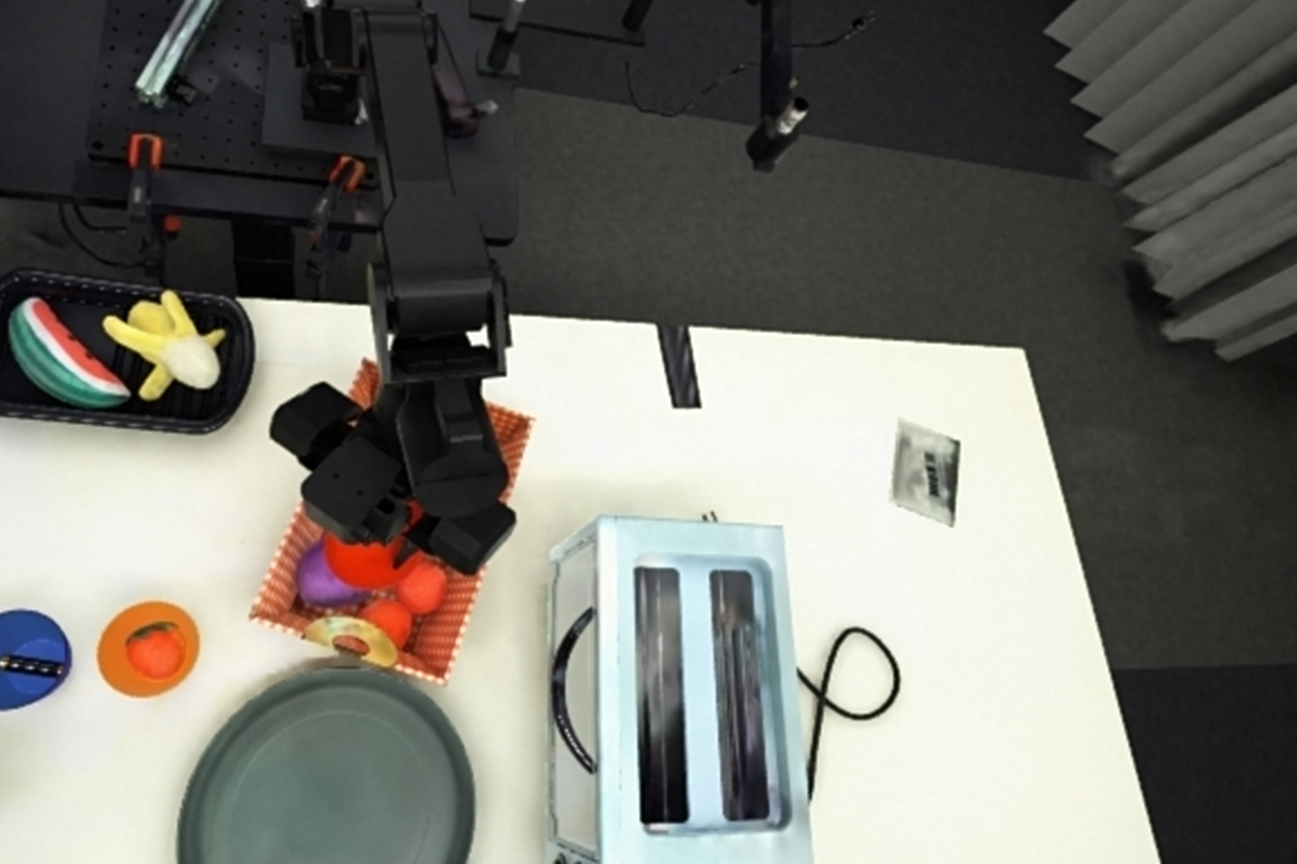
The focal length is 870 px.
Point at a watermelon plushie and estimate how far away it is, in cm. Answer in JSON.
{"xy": [52, 360], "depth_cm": 81.1}
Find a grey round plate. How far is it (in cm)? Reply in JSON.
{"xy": [283, 804], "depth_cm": 77.6}
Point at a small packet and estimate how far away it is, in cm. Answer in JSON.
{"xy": [921, 490], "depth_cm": 109.5}
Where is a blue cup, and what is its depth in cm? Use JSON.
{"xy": [50, 640], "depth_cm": 77.2}
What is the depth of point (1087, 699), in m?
1.064
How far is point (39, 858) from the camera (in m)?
0.717
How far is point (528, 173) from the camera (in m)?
2.050
